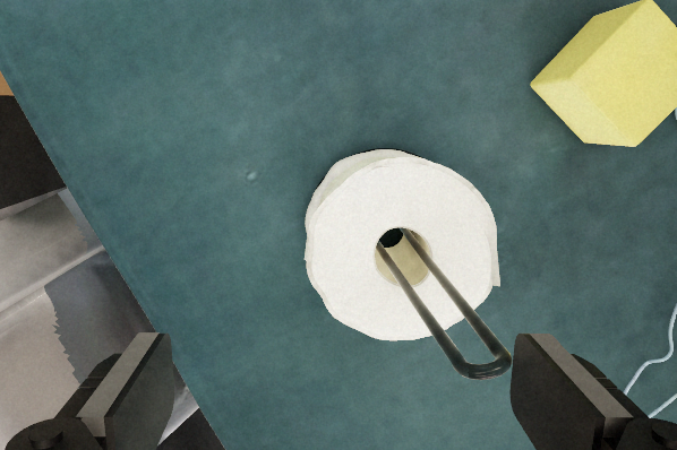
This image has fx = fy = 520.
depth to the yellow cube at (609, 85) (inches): 14
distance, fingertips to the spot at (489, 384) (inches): 16
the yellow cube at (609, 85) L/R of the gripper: right
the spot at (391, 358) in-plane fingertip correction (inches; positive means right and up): (+3, -7)
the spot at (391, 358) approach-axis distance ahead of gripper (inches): 12
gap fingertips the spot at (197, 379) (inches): 15
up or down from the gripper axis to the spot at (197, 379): down
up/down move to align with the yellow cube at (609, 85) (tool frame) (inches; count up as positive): +3
